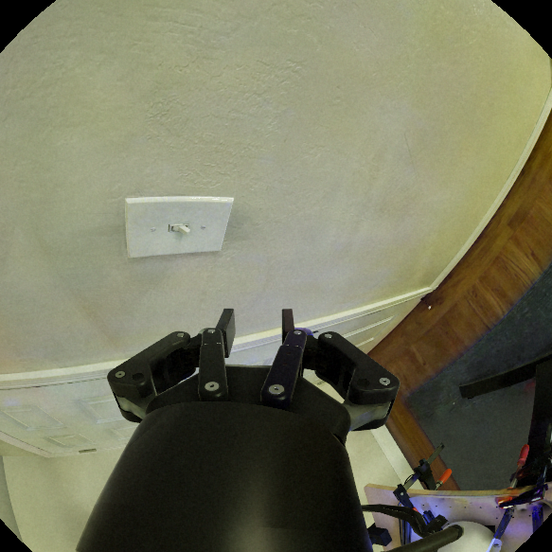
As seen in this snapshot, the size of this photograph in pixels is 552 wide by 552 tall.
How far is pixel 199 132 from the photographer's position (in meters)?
0.205

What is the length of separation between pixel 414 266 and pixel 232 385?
0.823 m

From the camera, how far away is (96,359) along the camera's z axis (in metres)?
0.359

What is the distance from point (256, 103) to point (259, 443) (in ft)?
0.869

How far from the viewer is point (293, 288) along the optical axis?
19.35 inches

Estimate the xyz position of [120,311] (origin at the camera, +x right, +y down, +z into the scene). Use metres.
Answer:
(-0.232, 0.050, 0.316)

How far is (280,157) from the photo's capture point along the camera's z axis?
10.54 inches

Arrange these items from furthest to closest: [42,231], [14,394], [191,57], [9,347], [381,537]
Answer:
[381,537]
[14,394]
[9,347]
[42,231]
[191,57]

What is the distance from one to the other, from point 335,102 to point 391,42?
0.412ft

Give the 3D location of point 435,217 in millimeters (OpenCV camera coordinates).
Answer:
(435, -165, 570)

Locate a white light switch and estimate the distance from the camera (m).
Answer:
(210, 211), 0.274 m

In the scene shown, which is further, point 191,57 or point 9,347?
point 9,347

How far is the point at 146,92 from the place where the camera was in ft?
0.499

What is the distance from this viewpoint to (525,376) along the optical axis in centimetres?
64.5

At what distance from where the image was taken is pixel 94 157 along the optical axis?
16.8 centimetres

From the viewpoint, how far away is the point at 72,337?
29.6 cm

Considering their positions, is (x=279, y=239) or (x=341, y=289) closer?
(x=279, y=239)

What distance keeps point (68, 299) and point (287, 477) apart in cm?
35.5
